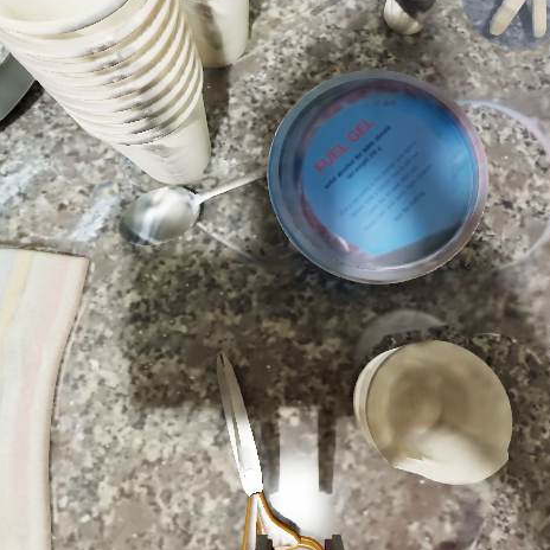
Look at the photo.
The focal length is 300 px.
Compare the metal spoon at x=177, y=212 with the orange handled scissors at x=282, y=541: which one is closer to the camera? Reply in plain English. When the metal spoon at x=177, y=212 and the orange handled scissors at x=282, y=541 are compared by distance to the camera, the closer is the orange handled scissors.
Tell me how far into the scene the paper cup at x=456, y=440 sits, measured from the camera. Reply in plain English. The paper cup at x=456, y=440 has a depth from the camera of 4.9 in.
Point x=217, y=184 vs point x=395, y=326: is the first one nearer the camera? no
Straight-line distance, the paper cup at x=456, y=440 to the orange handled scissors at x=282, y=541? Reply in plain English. The paper cup at x=456, y=440 and the orange handled scissors at x=282, y=541 are 3.8 in apart.
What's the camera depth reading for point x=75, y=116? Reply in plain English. From where the picture was taken, point x=75, y=116 is about 5.1 in away.
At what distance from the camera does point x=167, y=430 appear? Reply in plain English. Relative to the camera, point x=167, y=430 sits at a depth of 6.1 in.
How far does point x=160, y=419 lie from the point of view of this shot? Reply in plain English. In this image, the depth of point x=160, y=419 is roughly 6.1 in.
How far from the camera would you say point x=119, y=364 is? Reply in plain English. The camera sees point x=119, y=364 at a depth of 6.4 in.
